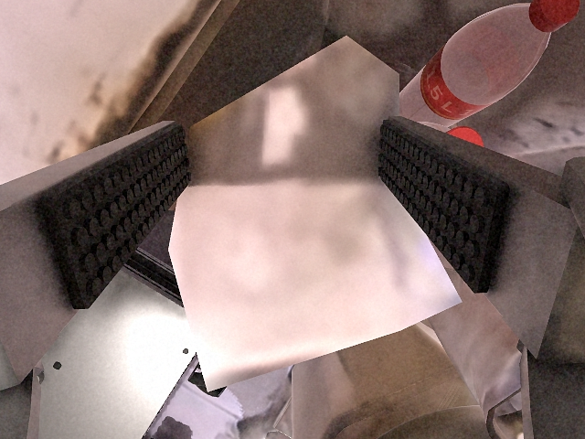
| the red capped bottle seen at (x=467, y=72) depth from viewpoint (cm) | 35.8 |
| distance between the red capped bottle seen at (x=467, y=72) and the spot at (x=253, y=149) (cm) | 32.3 |
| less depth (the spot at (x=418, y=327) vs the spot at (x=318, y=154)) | spot at (x=318, y=154) |
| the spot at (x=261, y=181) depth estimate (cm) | 12.6 |
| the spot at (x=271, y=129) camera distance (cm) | 12.6 |
